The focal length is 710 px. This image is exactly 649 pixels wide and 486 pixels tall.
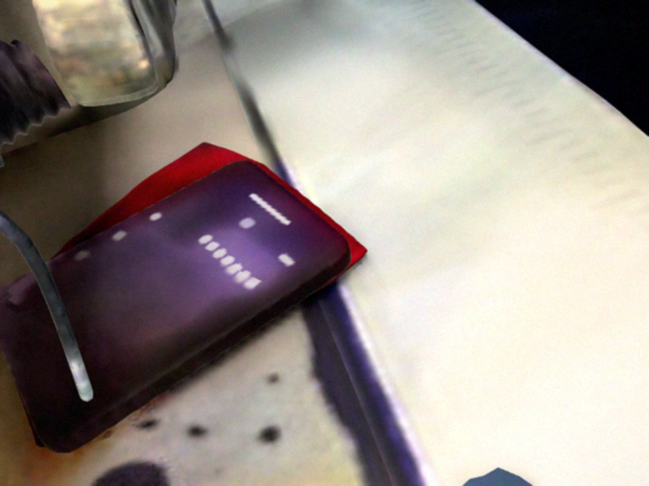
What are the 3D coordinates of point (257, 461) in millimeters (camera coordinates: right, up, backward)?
(-20, -66, -213)

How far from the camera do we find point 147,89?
0.368 feet

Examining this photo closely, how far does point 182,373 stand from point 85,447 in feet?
0.127

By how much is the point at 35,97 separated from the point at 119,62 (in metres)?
0.015

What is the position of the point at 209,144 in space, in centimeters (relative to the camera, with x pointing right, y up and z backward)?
(-5.7, 4.8, -34.8)

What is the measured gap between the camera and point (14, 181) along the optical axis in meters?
0.369

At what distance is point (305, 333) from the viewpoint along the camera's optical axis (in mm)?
248

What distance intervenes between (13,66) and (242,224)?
0.576 ft

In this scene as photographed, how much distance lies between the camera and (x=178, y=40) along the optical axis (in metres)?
0.464

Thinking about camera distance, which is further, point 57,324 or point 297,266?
point 297,266

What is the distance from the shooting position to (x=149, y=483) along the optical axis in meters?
0.215

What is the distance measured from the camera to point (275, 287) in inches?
9.84

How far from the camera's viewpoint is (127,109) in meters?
0.402

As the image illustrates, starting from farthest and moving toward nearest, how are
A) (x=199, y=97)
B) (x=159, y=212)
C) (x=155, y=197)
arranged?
1. (x=199, y=97)
2. (x=155, y=197)
3. (x=159, y=212)

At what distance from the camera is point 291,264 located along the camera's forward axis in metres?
0.257

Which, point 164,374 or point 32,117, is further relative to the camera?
point 164,374

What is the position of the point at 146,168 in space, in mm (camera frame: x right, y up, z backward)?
(-88, 37, -352)

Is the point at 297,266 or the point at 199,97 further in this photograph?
the point at 199,97

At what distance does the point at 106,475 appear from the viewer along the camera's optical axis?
0.723 feet

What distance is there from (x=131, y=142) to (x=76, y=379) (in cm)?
27.9

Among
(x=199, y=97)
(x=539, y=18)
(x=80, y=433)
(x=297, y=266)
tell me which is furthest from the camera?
(x=539, y=18)

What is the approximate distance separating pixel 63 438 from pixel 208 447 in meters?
0.045
